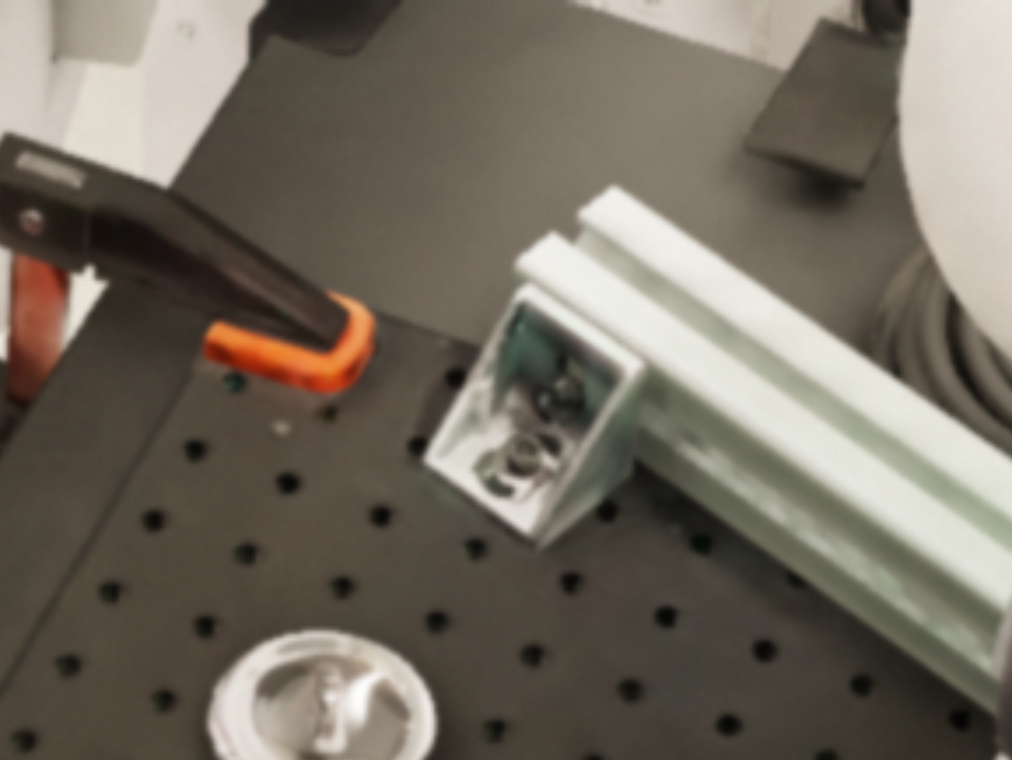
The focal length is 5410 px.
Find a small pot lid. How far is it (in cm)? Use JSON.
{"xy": [323, 688], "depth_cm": 127.7}
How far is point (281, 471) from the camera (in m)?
1.352
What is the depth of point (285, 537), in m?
1.338
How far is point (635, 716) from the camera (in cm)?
130.5
